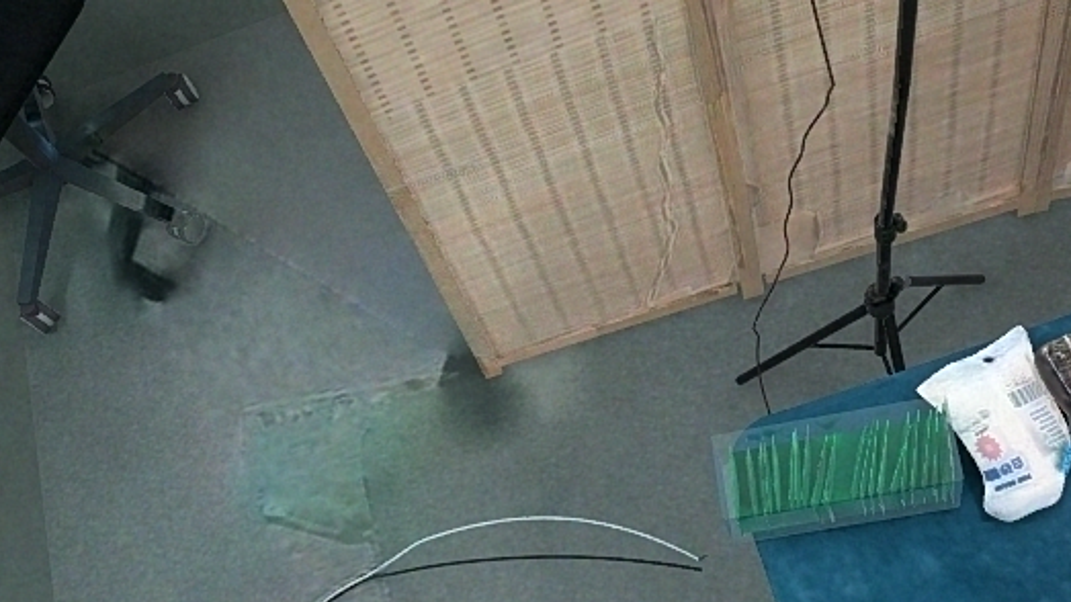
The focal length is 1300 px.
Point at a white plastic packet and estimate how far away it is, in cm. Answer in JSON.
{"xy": [1014, 422], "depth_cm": 140.0}
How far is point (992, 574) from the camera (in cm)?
139.4
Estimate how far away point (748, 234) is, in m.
2.223
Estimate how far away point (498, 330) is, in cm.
233.2
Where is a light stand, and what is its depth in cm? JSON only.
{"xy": [883, 283], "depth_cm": 185.4}
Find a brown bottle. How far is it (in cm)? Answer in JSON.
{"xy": [1069, 371], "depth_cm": 139.0}
